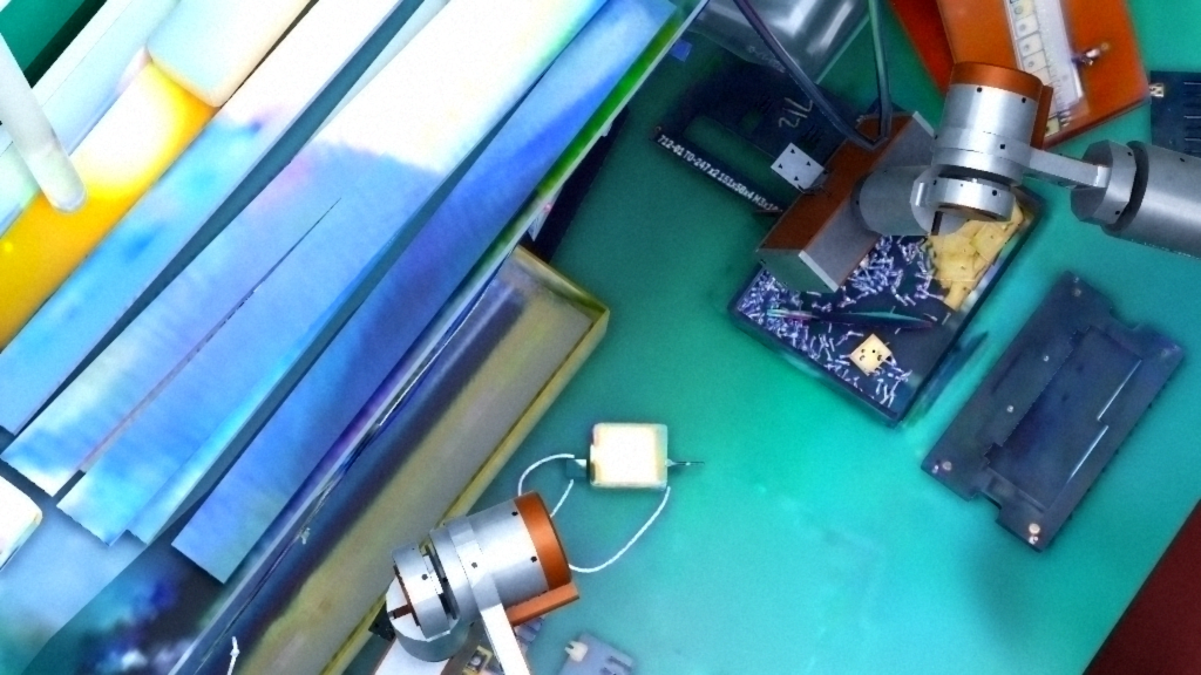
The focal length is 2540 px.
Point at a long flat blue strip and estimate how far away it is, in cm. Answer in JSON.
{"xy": [167, 502], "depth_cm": 176.0}
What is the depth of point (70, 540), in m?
1.764
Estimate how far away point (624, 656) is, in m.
2.037
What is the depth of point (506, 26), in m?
1.855
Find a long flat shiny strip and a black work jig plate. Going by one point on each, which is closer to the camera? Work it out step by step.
Long flat shiny strip: at (205, 168), depth ≈ 183.4 cm
Black work jig plate: at (1112, 367), depth ≈ 210.7 cm
Compare the depths: 183.4 < 210.7
Closer: long flat shiny strip
